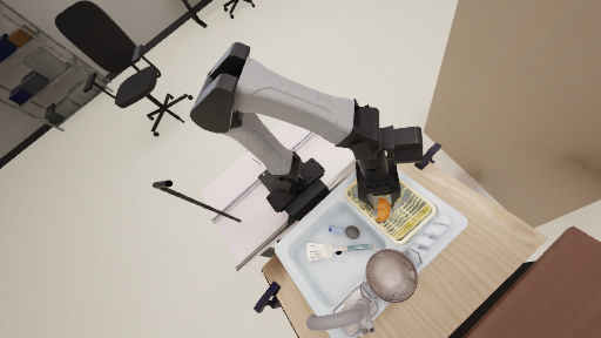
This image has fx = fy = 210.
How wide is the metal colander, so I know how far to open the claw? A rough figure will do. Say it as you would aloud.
Ten centimetres
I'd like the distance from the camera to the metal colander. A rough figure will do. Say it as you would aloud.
Forty-seven centimetres
